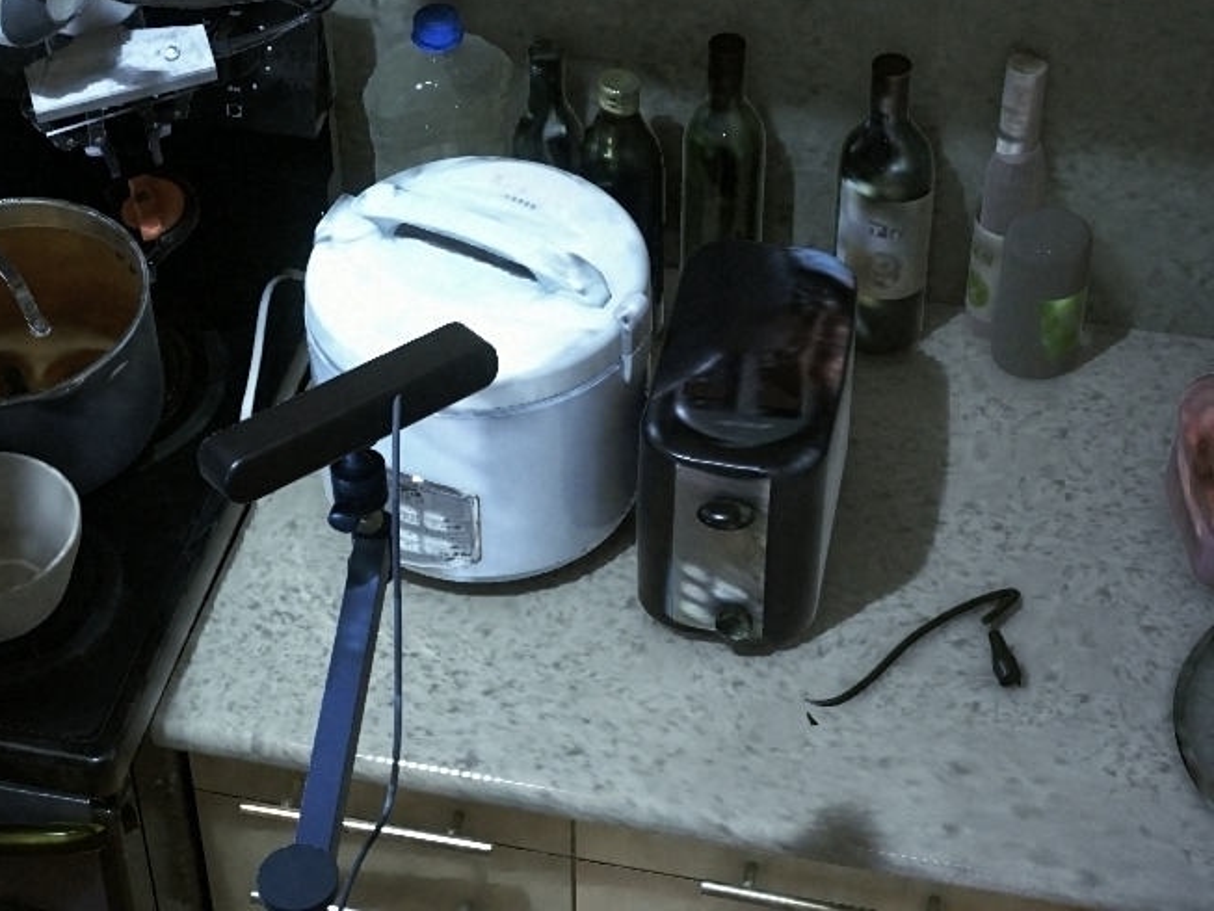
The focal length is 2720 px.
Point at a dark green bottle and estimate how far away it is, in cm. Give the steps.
Pixel: (889, 257)
Edge pixels: (835, 201), (933, 206)
Size in the image = sqrt((933 - 835)^2 + (206 - 201)^2) = 98 px
Real size ≈ 8.0 cm
Distance from the camera = focal length * real size / size in the image = 2720 * 8.0 / 98 = 222.0 cm
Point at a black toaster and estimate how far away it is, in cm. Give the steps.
Pixel: (781, 365)
Edge pixels: (707, 635), (778, 245)
Size in the image = sqrt((778 - 707)^2 + (635 - 245)^2) = 396 px
Real size ≈ 31.2 cm
Distance from the camera = focal length * real size / size in the image = 2720 * 31.2 / 396 = 214.3 cm
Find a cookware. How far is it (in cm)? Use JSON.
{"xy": [4, 322], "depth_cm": 205.9}
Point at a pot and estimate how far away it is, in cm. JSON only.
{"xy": [86, 421], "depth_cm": 207.7}
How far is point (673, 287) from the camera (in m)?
2.383
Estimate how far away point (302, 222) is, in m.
2.316
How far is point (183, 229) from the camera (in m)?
2.131
